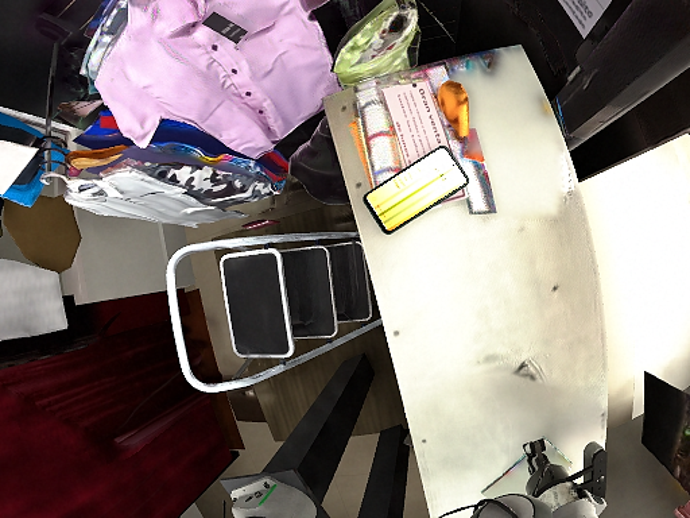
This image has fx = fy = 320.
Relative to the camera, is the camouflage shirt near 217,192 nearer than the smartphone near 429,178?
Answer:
no
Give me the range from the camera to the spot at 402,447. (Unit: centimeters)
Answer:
143.1 centimetres
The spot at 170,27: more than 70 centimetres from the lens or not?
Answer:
no
